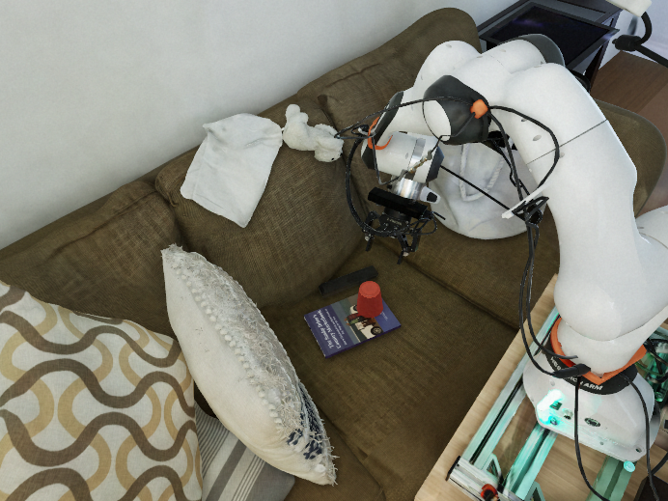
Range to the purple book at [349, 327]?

138.6 cm.

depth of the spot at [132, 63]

Its depth is about 120.5 cm.

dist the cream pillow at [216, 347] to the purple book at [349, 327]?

approx 53.6 cm

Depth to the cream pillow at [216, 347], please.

Approximately 91.7 cm.

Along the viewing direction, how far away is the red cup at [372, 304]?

Depth: 137.2 cm.

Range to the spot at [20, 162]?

The spot at [20, 162] sits about 112.8 cm away.

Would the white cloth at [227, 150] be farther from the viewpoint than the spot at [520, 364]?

Yep.

